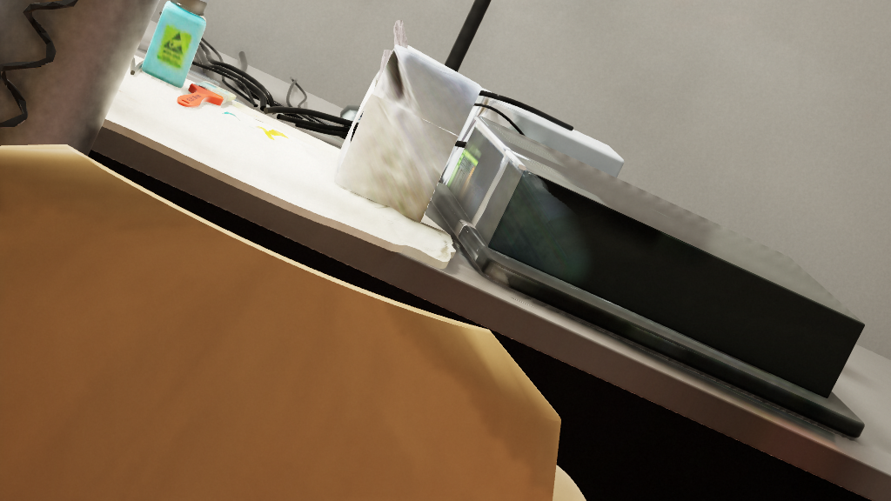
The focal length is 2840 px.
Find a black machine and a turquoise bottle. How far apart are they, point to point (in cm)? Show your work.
Black machine: at (775, 313), depth ≈ 280.1 cm
Turquoise bottle: at (177, 57), depth ≈ 290.6 cm
Gap across the image ≈ 65.2 cm
Depth gap = 290.6 - 280.1 = 10.5 cm
Total distance = √(gap across the image² + depth gap²) = √(65.2² + 10.5²) = 66.0 cm
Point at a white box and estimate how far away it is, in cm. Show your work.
Position in the image: (418, 86)
Edge pixels: (373, 200), (437, 60)
Span in the image = √((437 - 373)² + (200 - 60)²) = 154 px
Physical span ≈ 15.1 cm
Distance from the camera = focal length · physical span / span in the image = 2840 · 15.1 / 154 = 278.5 cm
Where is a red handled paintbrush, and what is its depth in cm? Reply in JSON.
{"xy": [206, 95], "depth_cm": 290.7}
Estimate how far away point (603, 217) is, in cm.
275.6
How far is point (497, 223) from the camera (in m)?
2.751
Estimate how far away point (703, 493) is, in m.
3.392
